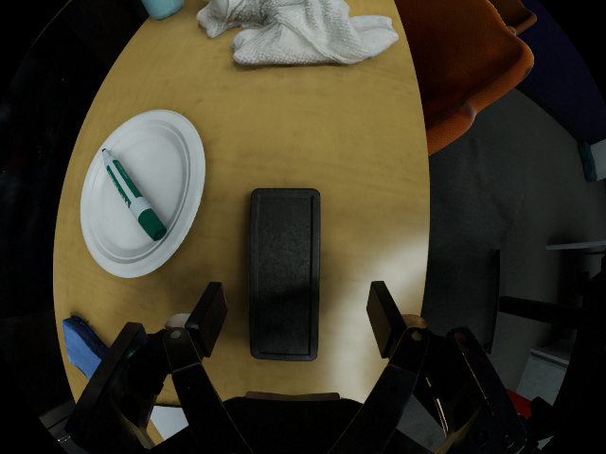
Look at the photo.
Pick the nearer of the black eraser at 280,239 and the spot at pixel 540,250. The black eraser at 280,239.
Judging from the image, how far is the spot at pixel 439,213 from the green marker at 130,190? 114.4cm.
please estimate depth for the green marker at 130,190 15.7cm.
